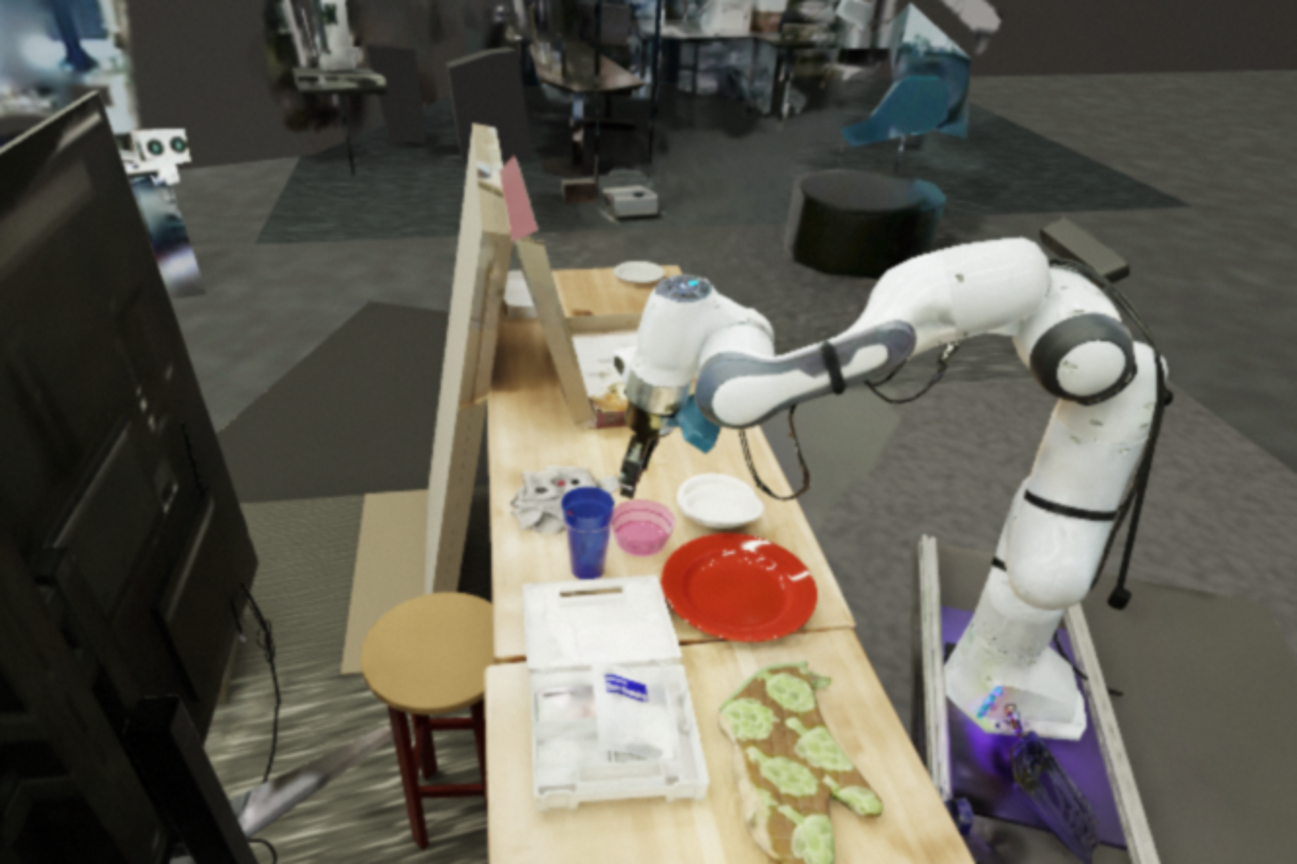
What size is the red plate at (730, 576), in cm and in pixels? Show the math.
Real size ≈ 26.1 cm
Edges: (661, 587), (816, 587)
Size in the image = 816 − 661 = 155 px
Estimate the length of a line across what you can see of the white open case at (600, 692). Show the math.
Real size ≈ 23.4 cm
Edges: (530, 698), (688, 686)
Size in the image = √((688 − 530)² + (698 − 686)²) = 158 px
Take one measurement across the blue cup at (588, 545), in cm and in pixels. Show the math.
Real size ≈ 16.1 cm
Edges: (588, 485), (588, 578)
Size in the image = 578 − 485 = 93 px
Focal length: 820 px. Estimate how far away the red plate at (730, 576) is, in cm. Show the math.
Distance from the camera = focal length × real size ÷ size in the image = 820 × 26.1 ÷ 155 = 138.1 cm
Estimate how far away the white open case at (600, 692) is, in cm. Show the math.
Distance from the camera = focal length × real size ÷ size in the image = 820 × 23.4 ÷ 158 = 121.4 cm
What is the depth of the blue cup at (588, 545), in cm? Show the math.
Distance from the camera = focal length × real size ÷ size in the image = 820 × 16.1 ÷ 93 = 142.0 cm
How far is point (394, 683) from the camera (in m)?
1.643
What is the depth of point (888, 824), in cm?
105.9
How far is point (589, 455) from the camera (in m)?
1.714
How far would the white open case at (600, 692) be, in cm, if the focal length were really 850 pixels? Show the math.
Distance from the camera = focal length × real size ÷ size in the image = 850 × 23.4 ÷ 158 = 125.9 cm
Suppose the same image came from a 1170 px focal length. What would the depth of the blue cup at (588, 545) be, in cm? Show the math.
Distance from the camera = focal length × real size ÷ size in the image = 1170 × 16.1 ÷ 93 = 202.5 cm
